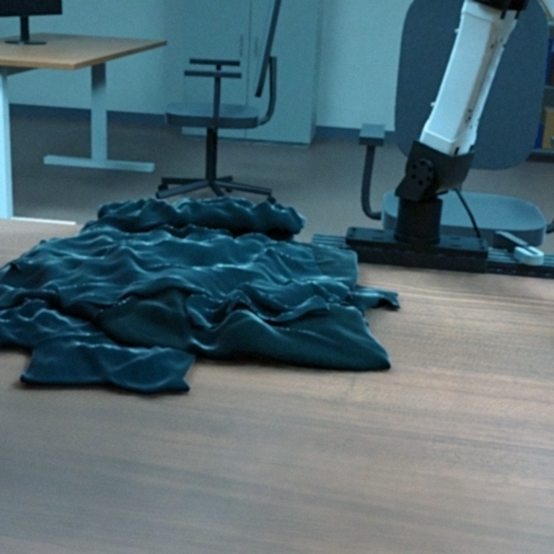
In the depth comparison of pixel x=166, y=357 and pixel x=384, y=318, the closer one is pixel x=166, y=357.
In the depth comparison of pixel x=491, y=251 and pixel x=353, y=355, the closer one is pixel x=353, y=355.
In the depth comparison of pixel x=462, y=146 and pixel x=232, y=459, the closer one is pixel x=232, y=459.
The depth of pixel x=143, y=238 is 1.203 meters.
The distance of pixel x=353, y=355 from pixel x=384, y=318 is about 0.158 meters.
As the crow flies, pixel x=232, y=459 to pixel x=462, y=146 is 0.641 meters.
